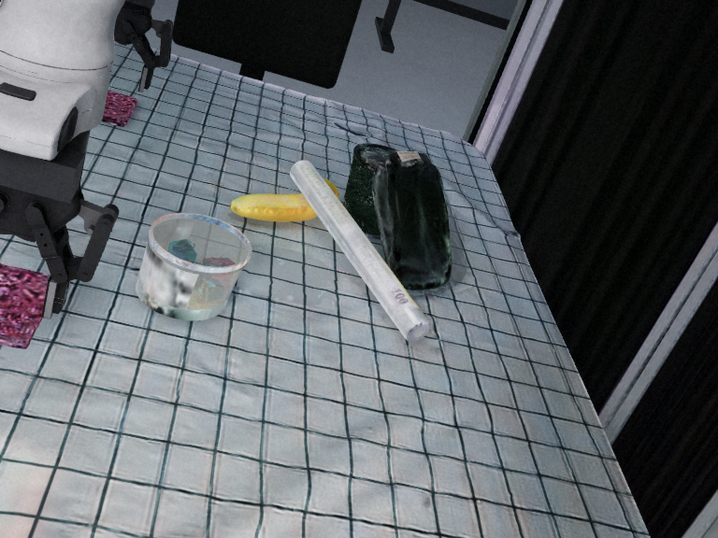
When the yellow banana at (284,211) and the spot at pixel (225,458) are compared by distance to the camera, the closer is the spot at pixel (225,458).
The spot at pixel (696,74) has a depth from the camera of 53.0 inches.
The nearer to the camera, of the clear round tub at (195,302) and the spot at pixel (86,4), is the spot at pixel (86,4).
